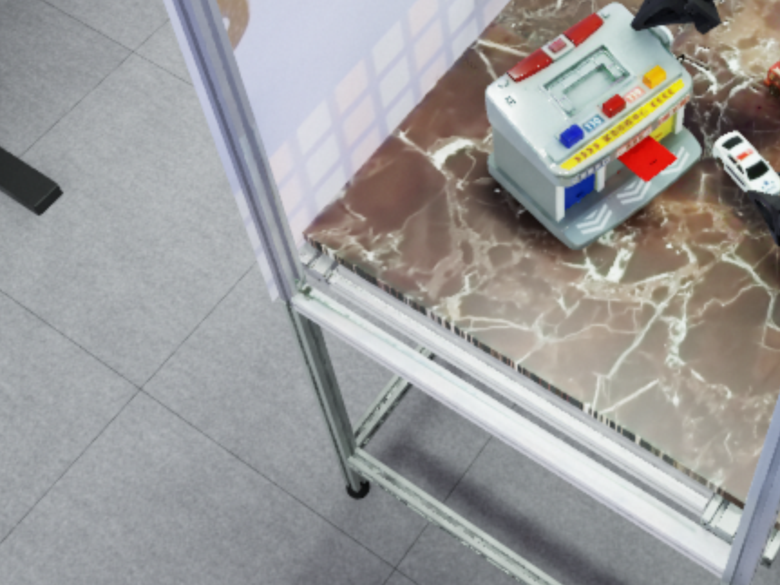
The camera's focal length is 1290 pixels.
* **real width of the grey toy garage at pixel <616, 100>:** 28 cm
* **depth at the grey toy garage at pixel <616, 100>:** 159 cm
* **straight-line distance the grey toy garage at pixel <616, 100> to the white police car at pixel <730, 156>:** 17 cm
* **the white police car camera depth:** 163 cm
